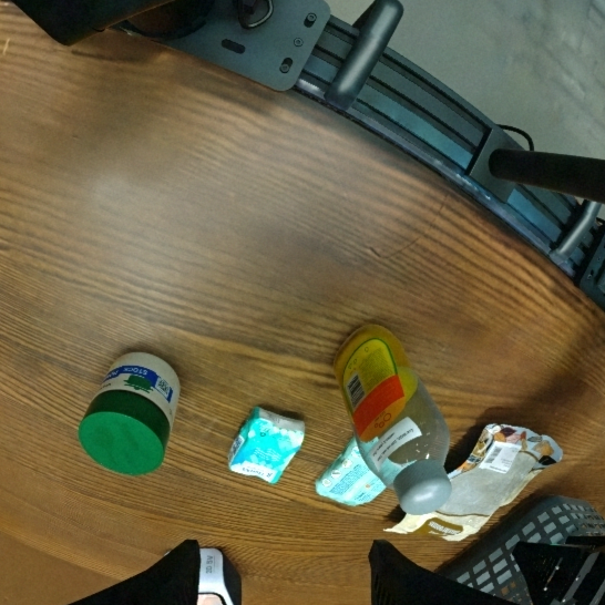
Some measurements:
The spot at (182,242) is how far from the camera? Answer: It's 10.8in away.
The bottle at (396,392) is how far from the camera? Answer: It's 9.2in away.
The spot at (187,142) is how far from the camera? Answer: It's 9.6in away.
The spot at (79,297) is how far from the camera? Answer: It's 11.0in away.
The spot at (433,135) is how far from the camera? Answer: It's 9.5in away.
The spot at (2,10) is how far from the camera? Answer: It's 6.7in away.
